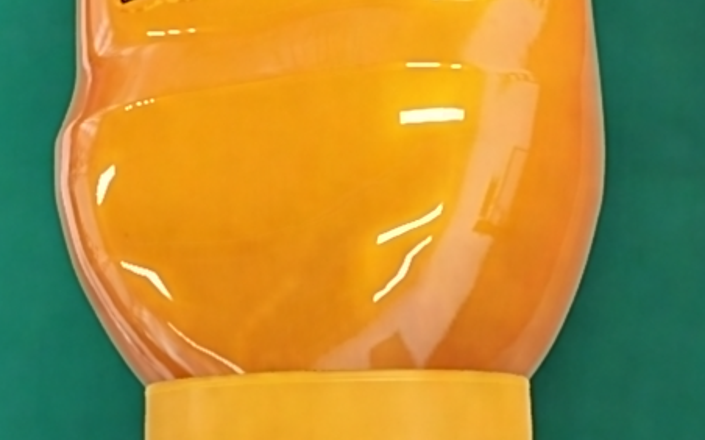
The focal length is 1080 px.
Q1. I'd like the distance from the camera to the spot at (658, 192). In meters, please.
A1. 0.188 meters

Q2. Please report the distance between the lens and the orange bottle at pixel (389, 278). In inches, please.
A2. 5.1 inches

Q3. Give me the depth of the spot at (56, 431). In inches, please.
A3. 8.4 inches

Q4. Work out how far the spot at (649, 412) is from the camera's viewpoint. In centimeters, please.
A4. 18.1 centimeters

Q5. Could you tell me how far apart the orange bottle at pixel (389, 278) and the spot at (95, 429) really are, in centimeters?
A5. 10.3 centimeters

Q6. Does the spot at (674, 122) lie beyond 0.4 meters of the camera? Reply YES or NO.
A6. NO

